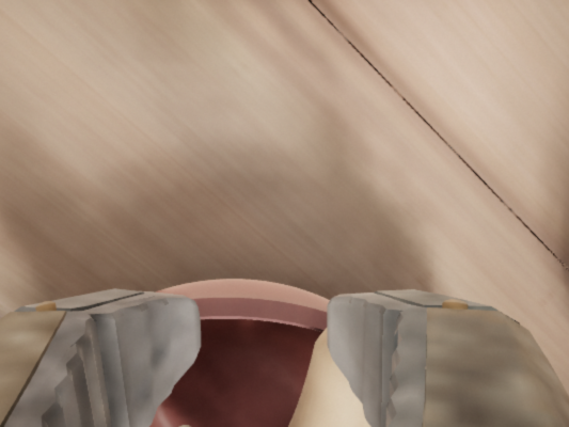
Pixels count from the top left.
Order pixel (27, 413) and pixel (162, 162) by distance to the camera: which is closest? Pixel (27, 413).
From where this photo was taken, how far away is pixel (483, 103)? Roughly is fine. Approximately 20cm.
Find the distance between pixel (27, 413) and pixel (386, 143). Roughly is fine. Approximately 16cm.
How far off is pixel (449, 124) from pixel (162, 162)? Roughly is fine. Approximately 9cm.
